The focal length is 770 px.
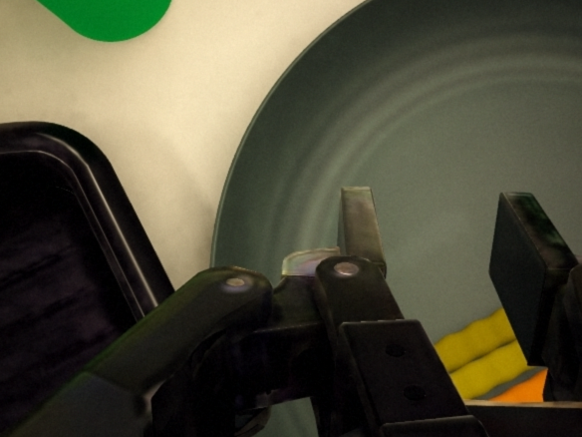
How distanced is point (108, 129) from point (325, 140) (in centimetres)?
8.9

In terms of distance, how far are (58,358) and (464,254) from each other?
15.5 cm

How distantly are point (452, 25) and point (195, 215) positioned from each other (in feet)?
0.414

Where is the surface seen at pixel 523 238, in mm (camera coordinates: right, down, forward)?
(46, 4, 151)

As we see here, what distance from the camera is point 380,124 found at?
30.1cm

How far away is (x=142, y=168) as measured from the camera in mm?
306

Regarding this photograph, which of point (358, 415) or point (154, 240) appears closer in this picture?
point (358, 415)

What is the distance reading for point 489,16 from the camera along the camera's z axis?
0.303m

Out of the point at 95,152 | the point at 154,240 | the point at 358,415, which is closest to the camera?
the point at 358,415

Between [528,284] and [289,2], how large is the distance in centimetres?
21.4

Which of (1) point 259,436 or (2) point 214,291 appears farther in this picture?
(1) point 259,436

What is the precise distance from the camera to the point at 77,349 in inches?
11.05

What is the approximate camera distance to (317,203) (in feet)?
0.956

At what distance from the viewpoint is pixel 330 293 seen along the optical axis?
0.120 metres

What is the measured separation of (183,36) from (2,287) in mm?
126

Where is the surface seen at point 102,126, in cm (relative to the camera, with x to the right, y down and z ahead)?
(-7.7, -3.8, 31.2)

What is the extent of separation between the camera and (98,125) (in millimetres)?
312

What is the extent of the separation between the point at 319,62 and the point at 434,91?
0.051 m

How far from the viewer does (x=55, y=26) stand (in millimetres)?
325

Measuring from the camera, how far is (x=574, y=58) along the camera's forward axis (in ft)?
1.005

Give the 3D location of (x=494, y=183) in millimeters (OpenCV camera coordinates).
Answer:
(78, -14, 293)

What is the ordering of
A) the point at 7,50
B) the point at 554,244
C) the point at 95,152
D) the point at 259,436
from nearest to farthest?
the point at 554,244
the point at 259,436
the point at 95,152
the point at 7,50
